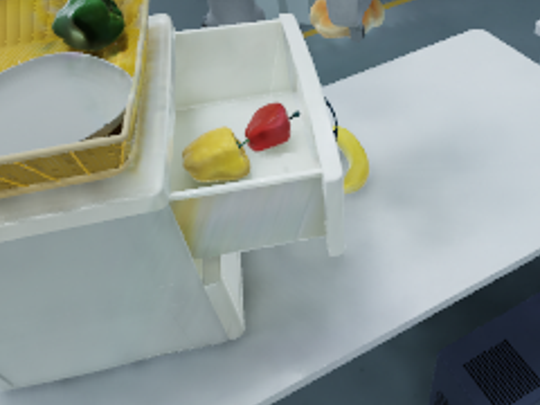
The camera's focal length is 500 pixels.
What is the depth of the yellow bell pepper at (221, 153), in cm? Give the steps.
Actual span ≈ 9.0 cm
Edge pixels: (182, 157), (244, 151)
Span in the image = √((244 − 182)² + (157 − 151)²) = 62 px
Distance from the camera = focal length × actual span ÷ span in the image = 500 × 9.0 ÷ 62 = 72.6 cm
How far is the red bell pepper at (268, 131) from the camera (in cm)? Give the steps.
Actual span ≈ 8.0 cm
Edge pixels: (260, 150), (281, 103)
Span in the image = √((281 − 260)² + (150 − 103)²) = 51 px
Distance from the camera = focal length × actual span ÷ span in the image = 500 × 8.0 ÷ 51 = 78.4 cm
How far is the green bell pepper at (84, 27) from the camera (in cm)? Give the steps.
Actual span ≈ 8.8 cm
Edge pixels: (67, 45), (112, 0)
Span in the image = √((112 − 67)² + (45 − 0)²) = 64 px
Distance from the camera = focal length × actual span ÷ span in the image = 500 × 8.8 ÷ 64 = 68.8 cm
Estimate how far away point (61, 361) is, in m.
0.703
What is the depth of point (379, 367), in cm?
146.8
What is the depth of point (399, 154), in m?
0.999
